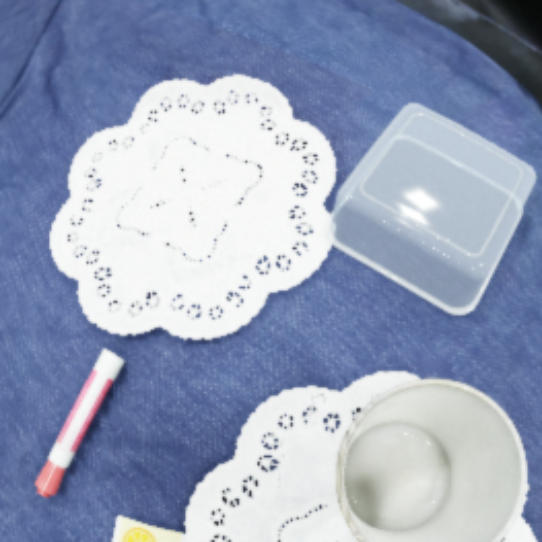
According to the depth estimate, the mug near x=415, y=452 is 0.304 metres from the camera.
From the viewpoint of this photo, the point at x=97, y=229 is 0.407 metres away.
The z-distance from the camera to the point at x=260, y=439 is 0.323 metres.
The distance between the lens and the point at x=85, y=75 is 0.500 metres.
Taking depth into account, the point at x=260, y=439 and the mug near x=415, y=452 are 0.107 metres apart.
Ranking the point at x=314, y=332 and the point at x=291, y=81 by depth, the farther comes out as the point at x=291, y=81.
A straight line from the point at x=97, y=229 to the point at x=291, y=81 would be 0.229 metres long.
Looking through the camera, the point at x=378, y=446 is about 0.309 metres away.
